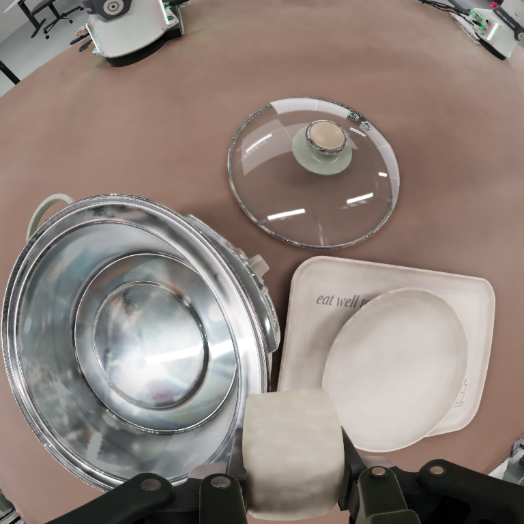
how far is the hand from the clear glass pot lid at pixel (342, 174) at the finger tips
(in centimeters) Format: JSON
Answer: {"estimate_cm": 26.0}
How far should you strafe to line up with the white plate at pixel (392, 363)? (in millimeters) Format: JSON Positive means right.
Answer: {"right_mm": 142}
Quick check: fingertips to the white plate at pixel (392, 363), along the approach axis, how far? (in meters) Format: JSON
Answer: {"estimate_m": 0.164}
